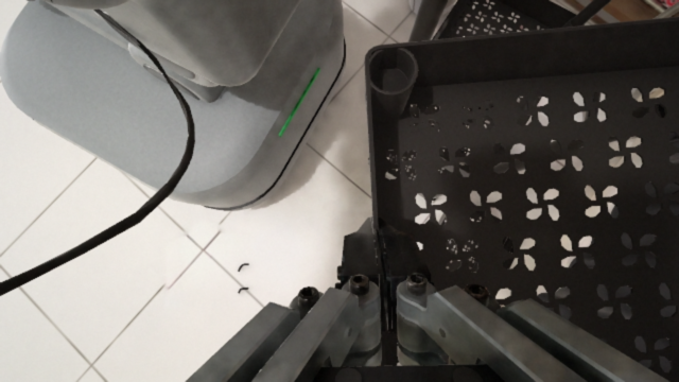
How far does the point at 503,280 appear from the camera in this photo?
137mm

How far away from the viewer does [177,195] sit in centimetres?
49.3

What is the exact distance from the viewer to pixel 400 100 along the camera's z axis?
12.2cm

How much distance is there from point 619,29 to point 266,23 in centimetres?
26.7

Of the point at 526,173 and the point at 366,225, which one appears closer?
the point at 366,225

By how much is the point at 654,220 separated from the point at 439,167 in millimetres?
107

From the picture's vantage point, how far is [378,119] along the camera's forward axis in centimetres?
14.6

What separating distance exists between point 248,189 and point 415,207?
0.457 m

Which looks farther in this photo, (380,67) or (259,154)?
(259,154)

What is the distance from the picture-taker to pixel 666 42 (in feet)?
0.391

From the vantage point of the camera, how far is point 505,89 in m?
0.145

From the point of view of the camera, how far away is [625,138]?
0.138 m

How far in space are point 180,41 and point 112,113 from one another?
1.237 feet

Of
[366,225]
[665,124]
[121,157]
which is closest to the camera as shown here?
[366,225]

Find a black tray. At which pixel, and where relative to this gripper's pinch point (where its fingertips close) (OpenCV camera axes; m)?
[651, 51], offset (0.129, -0.081, -0.013)

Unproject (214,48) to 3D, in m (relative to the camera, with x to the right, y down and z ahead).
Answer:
(-0.109, -0.125, 0.234)

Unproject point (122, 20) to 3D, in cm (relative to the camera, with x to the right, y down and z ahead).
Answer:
(-19.7, -15.5, 24.3)

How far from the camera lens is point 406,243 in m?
0.093
